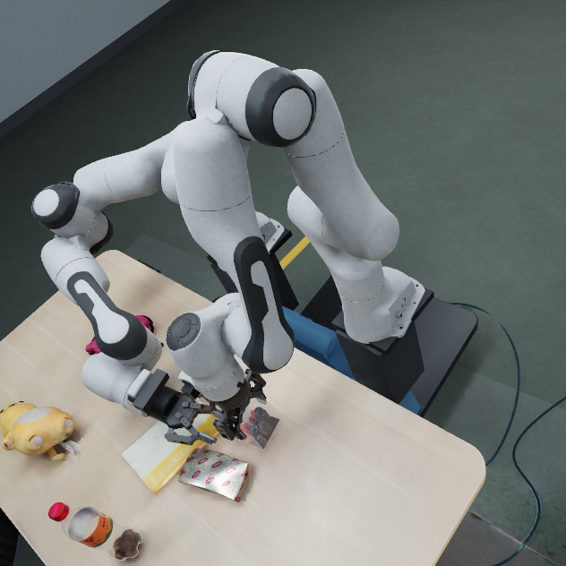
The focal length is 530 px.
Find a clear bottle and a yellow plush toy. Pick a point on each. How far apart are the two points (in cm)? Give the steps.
Clear bottle: pixel (115, 538), depth ≈ 101.9 cm
Yellow plush toy: pixel (13, 424), depth ≈ 126.9 cm
Offset across the image ≈ 39.4 cm
Depth offset = 126.9 - 101.9 = 25.0 cm
Distance = √(offset across the image² + depth offset²) = √(39.4² + 25.0²) = 46.7 cm
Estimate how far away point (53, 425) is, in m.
1.250
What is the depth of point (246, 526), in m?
1.070
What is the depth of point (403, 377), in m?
1.403
